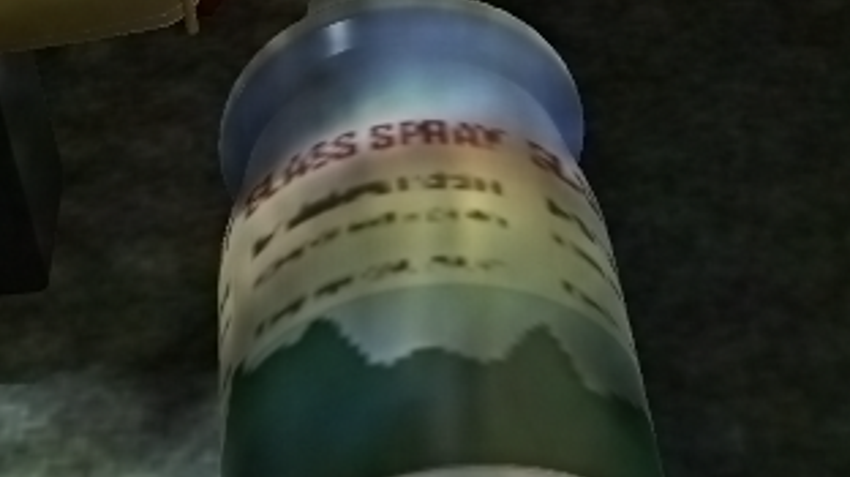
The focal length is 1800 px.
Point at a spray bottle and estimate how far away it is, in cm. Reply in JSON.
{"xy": [431, 462], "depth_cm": 29.4}
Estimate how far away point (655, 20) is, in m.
0.511
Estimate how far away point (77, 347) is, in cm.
43.7
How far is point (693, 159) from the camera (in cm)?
46.6
